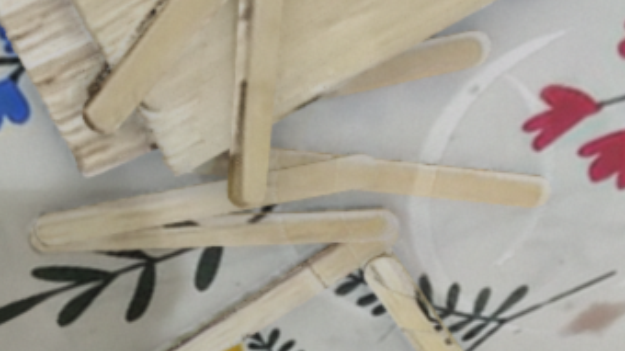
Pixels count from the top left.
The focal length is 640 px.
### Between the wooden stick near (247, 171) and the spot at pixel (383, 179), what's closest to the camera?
the wooden stick near (247, 171)

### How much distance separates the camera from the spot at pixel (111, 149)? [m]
approx. 0.180 m

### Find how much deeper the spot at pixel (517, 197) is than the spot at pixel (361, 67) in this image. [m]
approx. 0.043 m

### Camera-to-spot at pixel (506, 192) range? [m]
approx. 0.209 m

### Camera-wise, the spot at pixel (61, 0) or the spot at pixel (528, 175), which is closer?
the spot at pixel (61, 0)

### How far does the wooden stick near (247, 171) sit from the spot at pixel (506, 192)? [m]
approx. 0.086 m

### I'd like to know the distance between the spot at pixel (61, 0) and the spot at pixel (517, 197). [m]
approx. 0.147 m

